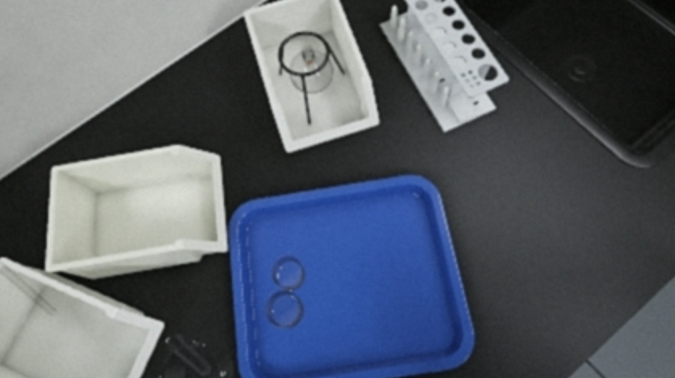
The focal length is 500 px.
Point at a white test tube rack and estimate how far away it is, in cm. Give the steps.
Location: (459, 92)
Endpoints: (407, 72), (475, 30)
Span in the image = √((475 − 407)² + (72 − 30)²) = 80 px
Actual span ≈ 13.6 cm
Distance = focal length × actual span ÷ span in the image = 500 × 13.6 ÷ 80 = 85.0 cm
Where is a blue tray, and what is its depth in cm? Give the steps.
Location: (364, 308)
Endpoints: (233, 302), (458, 267)
Span in the image = √((458 − 233)² + (302 − 267)²) = 228 px
Actual span ≈ 33.5 cm
Distance = focal length × actual span ÷ span in the image = 500 × 33.5 ÷ 228 = 73.5 cm
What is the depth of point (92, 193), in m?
0.846
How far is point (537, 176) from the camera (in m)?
0.804
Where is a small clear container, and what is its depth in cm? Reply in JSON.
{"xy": [279, 304], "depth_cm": 75.5}
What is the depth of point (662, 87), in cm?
112.4
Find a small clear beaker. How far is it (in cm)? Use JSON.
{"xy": [285, 267], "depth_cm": 77.5}
